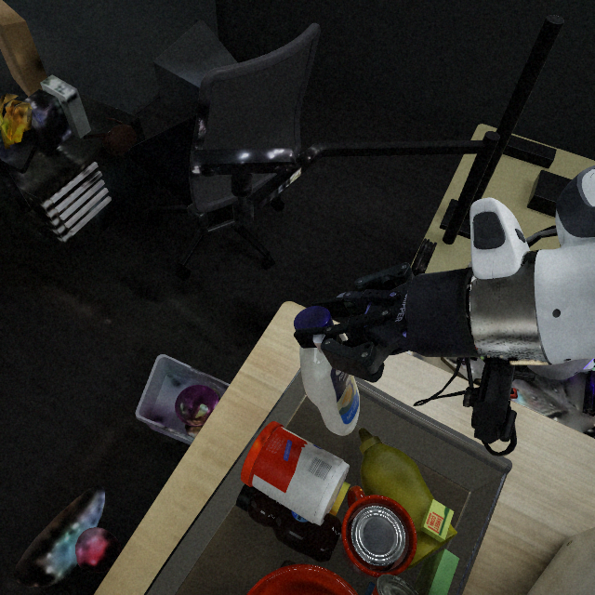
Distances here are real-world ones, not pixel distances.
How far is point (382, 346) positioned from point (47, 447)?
1.69 m

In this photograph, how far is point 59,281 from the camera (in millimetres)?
2141

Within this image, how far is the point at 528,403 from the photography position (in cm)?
103.5

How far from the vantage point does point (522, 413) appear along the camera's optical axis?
0.78m

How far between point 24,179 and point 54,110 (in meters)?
0.30

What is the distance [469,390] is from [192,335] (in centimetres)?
169.5

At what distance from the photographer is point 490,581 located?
64.1cm

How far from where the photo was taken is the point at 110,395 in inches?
72.71

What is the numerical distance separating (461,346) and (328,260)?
75.10 inches

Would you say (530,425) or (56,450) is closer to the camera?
(530,425)

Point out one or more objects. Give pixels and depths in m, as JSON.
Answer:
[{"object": "red white container", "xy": [298, 485], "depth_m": 0.593}]

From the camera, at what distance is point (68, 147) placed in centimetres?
207.6

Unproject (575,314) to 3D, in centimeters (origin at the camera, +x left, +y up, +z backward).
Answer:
(-18.7, -1.2, -32.9)

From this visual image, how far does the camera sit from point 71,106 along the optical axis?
2.00 meters

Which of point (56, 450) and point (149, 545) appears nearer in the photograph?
point (149, 545)

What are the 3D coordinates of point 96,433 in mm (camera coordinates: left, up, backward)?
(727, -492, -1760)

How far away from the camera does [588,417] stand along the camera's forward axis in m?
1.02

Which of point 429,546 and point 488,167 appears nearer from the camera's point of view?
point 429,546
